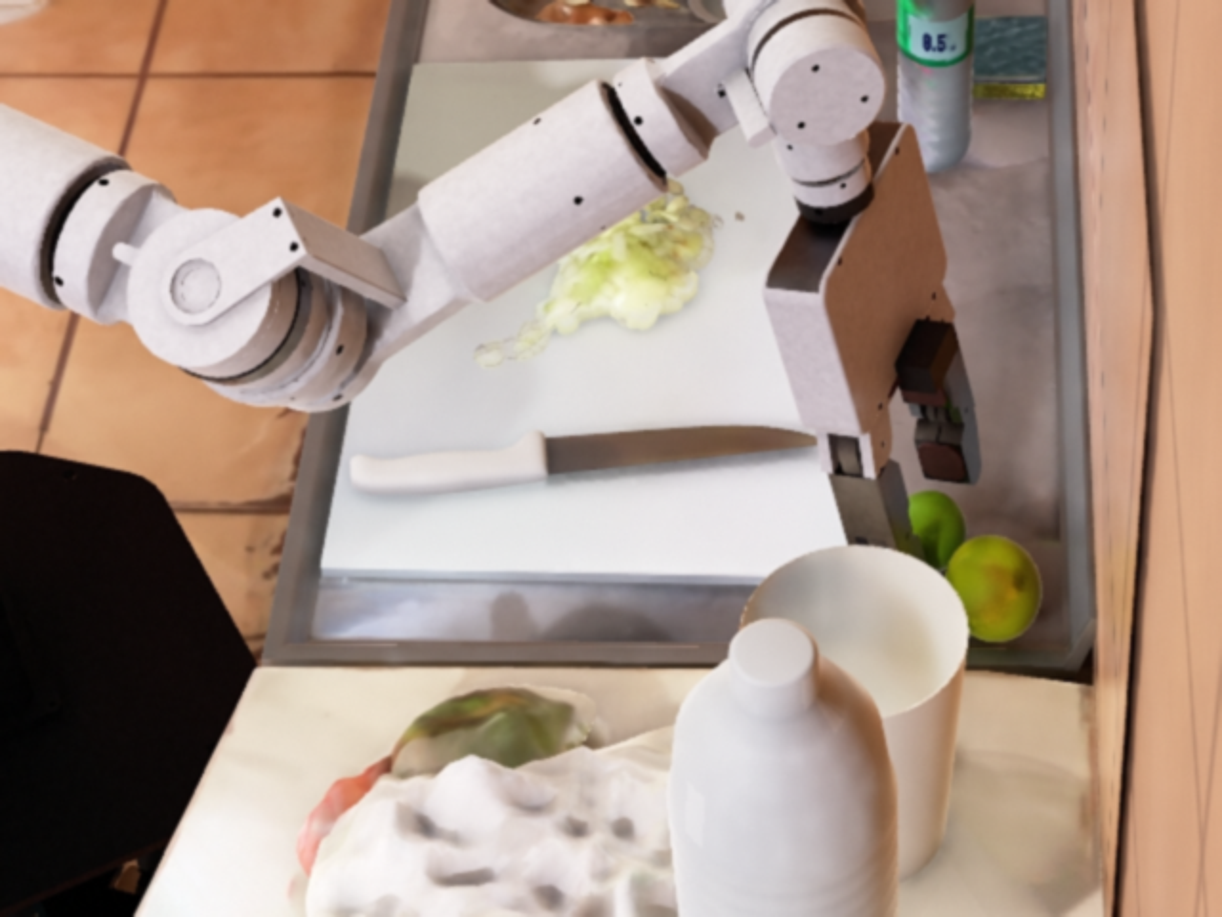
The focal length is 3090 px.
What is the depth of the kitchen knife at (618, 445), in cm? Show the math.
True span ≈ 28.3 cm
Edges: (351, 481), (766, 426)
Apparent span = √((766 - 351)² + (481 - 426)²) = 419 px
Depth = focal length × true span / apparent span = 3090 × 28.3 / 419 = 208.7 cm
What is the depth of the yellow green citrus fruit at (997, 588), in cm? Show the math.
True span ≈ 6.9 cm
Edges: (976, 537), (1017, 635)
Apparent span = √((1017 - 976)² + (635 - 537)²) = 106 px
Depth = focal length × true span / apparent span = 3090 × 6.9 / 106 = 201.1 cm
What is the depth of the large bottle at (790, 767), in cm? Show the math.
True span ≈ 11.4 cm
Edges: (670, 767), (893, 767)
Apparent span = 893 - 670 = 223 px
Depth = focal length × true span / apparent span = 3090 × 11.4 / 223 = 158.0 cm
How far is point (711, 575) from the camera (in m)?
2.019
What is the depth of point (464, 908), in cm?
174.0
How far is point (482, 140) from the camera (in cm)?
233.2
